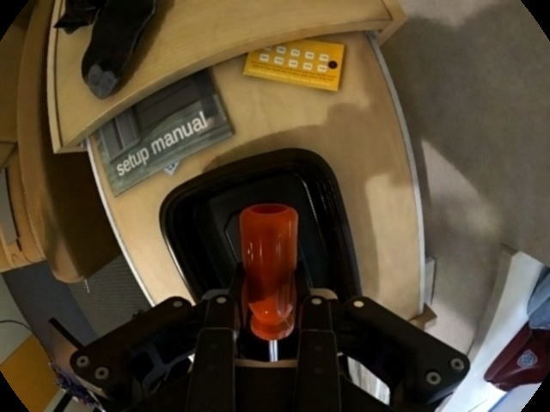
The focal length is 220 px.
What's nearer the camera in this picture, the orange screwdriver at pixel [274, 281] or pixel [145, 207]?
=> the orange screwdriver at pixel [274, 281]
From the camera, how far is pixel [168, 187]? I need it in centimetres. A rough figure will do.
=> 20 cm
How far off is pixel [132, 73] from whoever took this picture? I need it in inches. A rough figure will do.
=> 6 in
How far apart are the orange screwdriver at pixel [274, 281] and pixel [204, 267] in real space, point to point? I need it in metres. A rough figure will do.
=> 0.12 m
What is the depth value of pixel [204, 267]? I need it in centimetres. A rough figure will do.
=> 20 cm
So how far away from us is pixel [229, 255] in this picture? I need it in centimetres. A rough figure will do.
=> 22 cm
